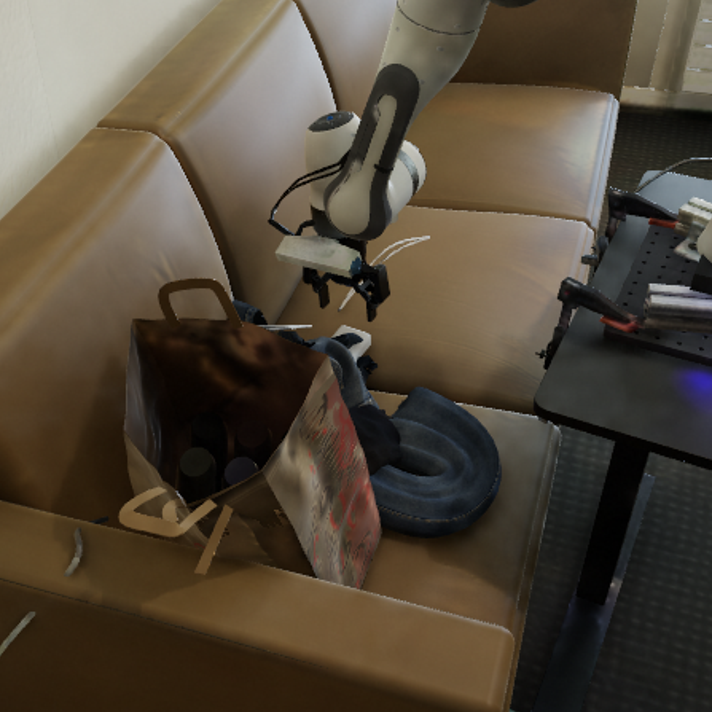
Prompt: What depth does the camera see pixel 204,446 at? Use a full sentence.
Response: The photo places pixel 204,446 at a depth of 46.3 inches.

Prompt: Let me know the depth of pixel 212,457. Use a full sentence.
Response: The z-distance from the camera to pixel 212,457 is 45.4 inches.

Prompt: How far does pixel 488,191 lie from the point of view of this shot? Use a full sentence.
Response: Pixel 488,191 has a depth from the camera of 83.0 inches.

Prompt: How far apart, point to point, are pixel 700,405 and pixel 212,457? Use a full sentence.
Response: The straight-line distance between pixel 700,405 and pixel 212,457 is 22.5 inches.

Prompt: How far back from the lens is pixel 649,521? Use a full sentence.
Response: Relative to the camera, pixel 649,521 sits at a depth of 78.5 inches.

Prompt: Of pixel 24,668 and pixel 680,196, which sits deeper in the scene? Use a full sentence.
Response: Looking at pixel 24,668 and pixel 680,196, the one further back is pixel 680,196.

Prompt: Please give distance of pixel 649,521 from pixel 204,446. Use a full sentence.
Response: The straight-line distance between pixel 649,521 and pixel 204,446 is 44.6 inches.

